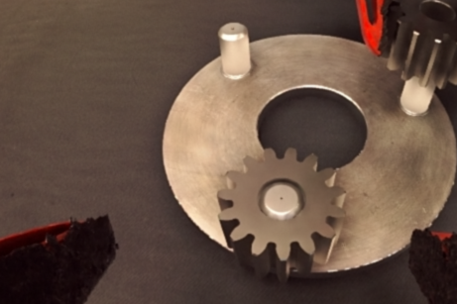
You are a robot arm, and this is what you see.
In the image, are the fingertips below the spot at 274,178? Yes.
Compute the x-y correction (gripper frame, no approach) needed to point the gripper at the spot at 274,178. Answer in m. It's 0.002 m to the right and 0.013 m up.
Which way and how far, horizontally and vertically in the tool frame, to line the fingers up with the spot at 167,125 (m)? The sideways and vertical offset from the gripper's axis to the spot at 167,125 is 0.049 m to the left and 0.029 m up.
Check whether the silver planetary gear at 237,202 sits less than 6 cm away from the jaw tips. yes
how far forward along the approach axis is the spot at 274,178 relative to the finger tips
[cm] Approx. 4.3 cm.
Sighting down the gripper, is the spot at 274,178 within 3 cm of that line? yes
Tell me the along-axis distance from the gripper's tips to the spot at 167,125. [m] The spot at 167,125 is 0.092 m ahead.
